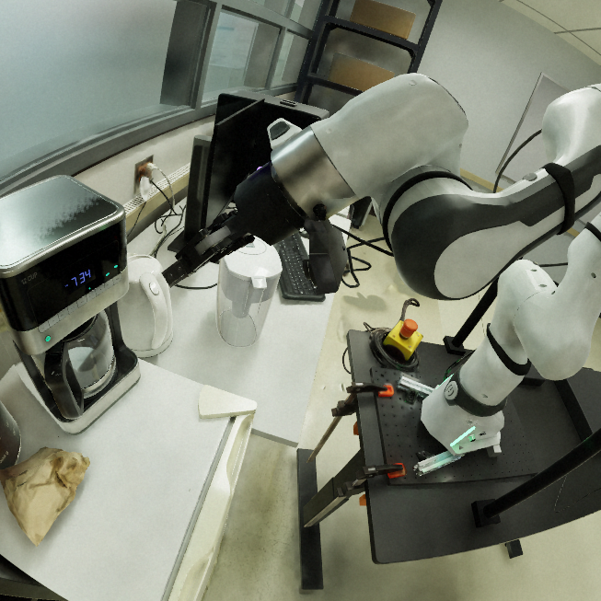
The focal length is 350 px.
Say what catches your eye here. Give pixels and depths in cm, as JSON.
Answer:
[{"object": "water filter pitcher", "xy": [241, 316], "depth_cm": 83.0}, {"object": "crumpled brown paper bag", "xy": [56, 479], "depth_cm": 39.4}, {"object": "yellow emergency stop box", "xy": [405, 331], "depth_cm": 85.0}]

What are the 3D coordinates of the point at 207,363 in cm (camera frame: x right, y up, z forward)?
(-23.9, -16.0, 86.5)

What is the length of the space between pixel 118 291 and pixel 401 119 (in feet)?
1.408

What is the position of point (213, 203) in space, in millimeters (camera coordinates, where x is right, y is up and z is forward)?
(-246, 274, 944)

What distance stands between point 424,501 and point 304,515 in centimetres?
75.4

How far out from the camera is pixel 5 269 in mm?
278

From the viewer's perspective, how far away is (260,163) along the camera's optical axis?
55.43 inches

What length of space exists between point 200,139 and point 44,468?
954 millimetres

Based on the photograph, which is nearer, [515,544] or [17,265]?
[17,265]

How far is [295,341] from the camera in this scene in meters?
1.000

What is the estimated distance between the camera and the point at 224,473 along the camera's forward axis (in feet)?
1.768

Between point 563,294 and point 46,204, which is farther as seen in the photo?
point 563,294

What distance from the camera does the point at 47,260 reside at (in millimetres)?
319

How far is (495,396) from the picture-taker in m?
0.562

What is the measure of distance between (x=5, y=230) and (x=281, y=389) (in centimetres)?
70.2

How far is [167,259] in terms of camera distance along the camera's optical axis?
1135 mm

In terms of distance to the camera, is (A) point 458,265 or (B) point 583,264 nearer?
(A) point 458,265

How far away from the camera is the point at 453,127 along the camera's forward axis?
26.1 centimetres
